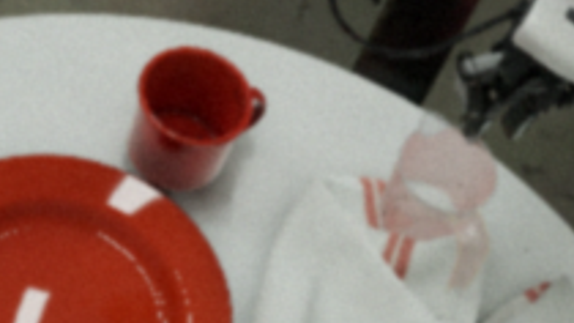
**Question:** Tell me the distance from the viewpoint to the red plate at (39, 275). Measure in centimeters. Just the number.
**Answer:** 152

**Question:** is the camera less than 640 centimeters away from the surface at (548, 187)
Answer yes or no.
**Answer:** Yes.

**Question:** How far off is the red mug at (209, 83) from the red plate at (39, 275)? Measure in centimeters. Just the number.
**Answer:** 21

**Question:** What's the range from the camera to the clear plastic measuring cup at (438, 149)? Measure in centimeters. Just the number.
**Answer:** 162

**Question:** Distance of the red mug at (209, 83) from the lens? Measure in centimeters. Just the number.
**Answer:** 162

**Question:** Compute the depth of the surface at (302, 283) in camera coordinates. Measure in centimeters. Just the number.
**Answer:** 157

